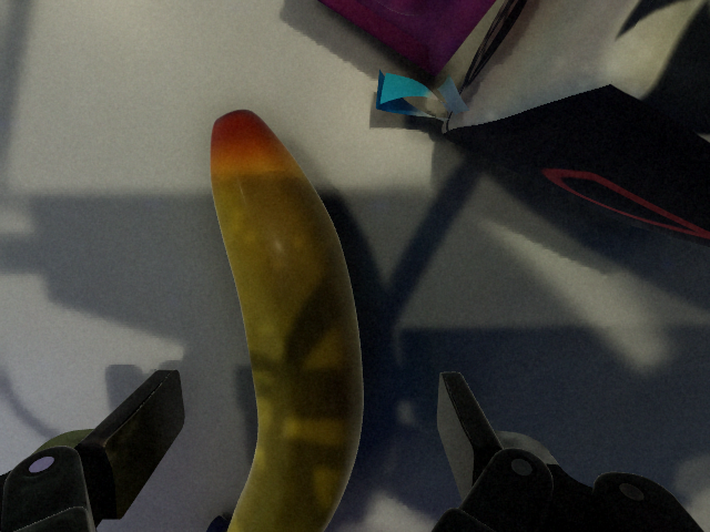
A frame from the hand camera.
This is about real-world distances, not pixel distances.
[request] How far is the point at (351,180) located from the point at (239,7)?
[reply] roughly 2.5 inches
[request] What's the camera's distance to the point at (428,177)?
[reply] roughly 5.1 inches
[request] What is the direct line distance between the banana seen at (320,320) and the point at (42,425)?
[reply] roughly 5.6 inches
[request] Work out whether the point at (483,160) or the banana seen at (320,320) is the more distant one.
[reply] the point at (483,160)
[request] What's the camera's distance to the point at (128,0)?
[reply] roughly 4.5 inches
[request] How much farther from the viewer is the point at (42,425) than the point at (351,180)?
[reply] roughly 1.0 inches
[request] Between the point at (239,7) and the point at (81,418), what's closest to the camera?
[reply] the point at (239,7)
